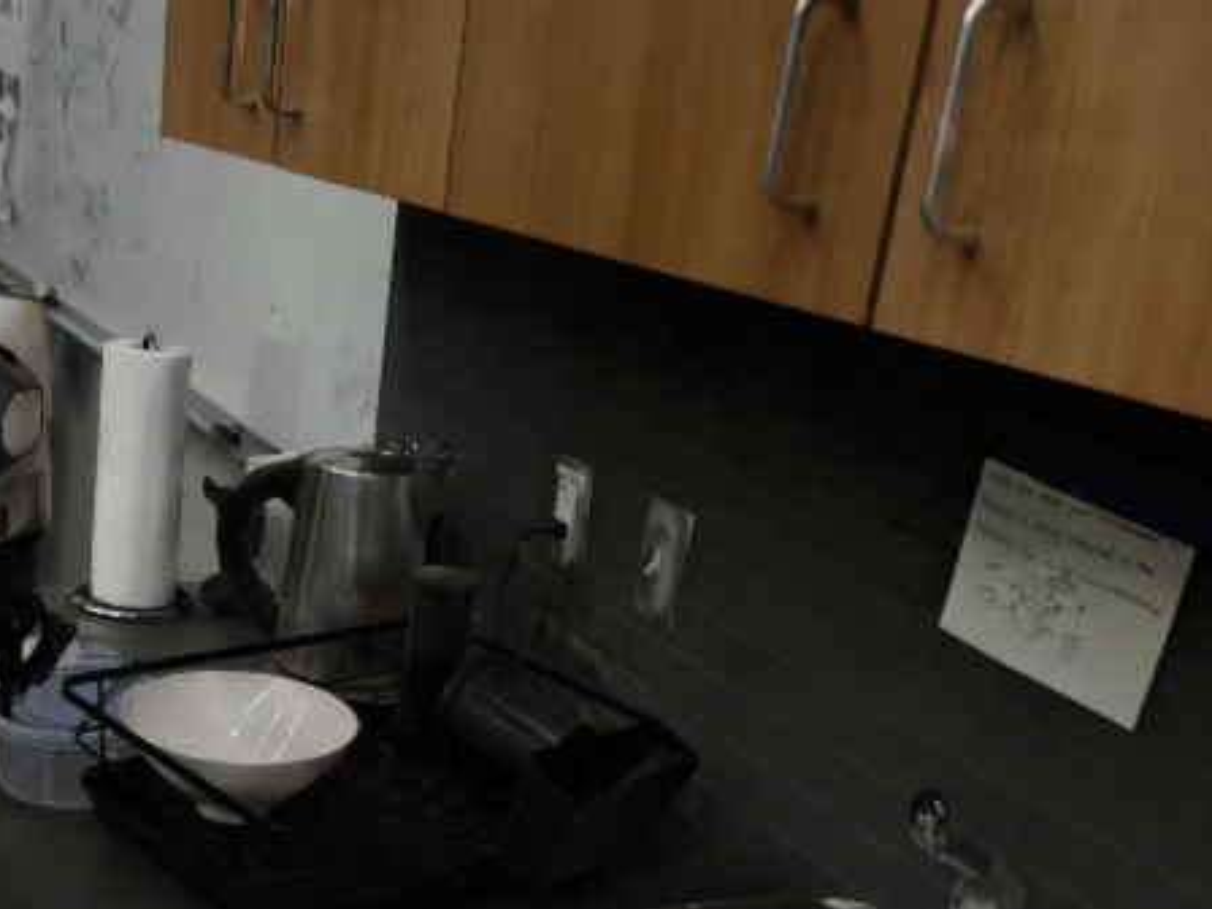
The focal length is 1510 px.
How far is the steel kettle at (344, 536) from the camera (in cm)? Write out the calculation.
Physical size ≈ 22.2 cm
Edge pixels: (221, 557), (430, 522)
Apparent size = sqrt((430 - 221)^2 + (557 - 522)^2) = 212 px
Distance from the camera = focal length * physical size / apparent size = 1510 * 22.2 / 212 = 158.1 cm
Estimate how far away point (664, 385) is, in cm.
137.3
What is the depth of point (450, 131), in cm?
108.0
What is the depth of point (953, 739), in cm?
109.4
